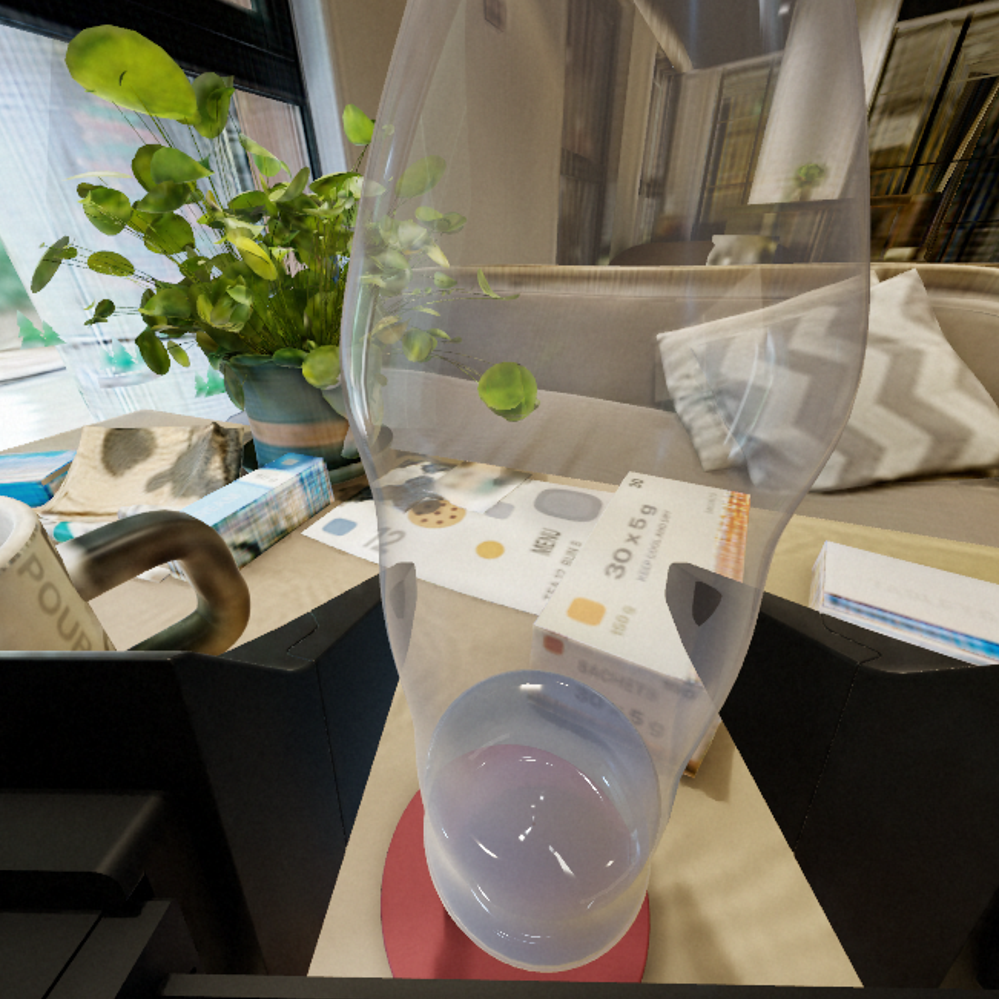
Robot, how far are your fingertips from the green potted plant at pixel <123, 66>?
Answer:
approximately 15 inches
